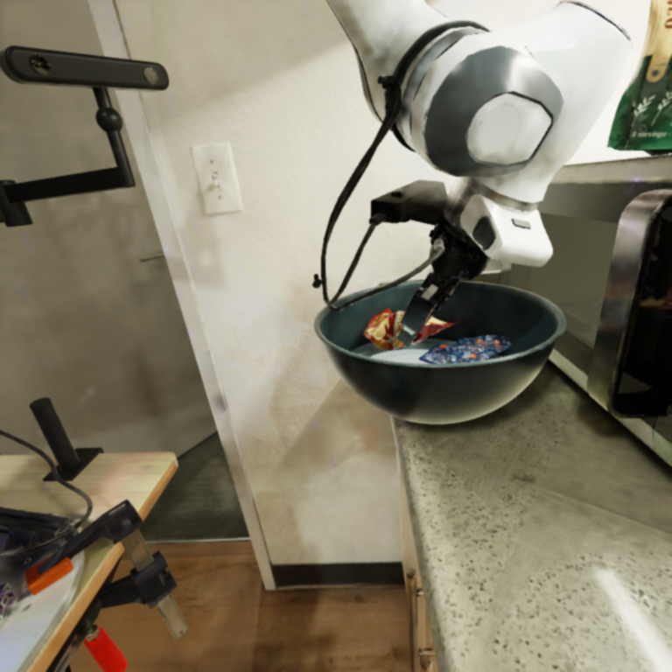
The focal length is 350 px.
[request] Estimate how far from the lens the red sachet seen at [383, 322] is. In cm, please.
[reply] 52.3
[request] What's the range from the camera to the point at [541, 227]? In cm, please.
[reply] 34.5
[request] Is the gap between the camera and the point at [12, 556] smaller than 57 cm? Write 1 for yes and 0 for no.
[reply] 1
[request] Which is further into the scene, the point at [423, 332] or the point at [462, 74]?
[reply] point at [423, 332]
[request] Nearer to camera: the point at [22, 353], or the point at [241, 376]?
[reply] point at [241, 376]
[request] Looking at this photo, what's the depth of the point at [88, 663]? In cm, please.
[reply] 98.3
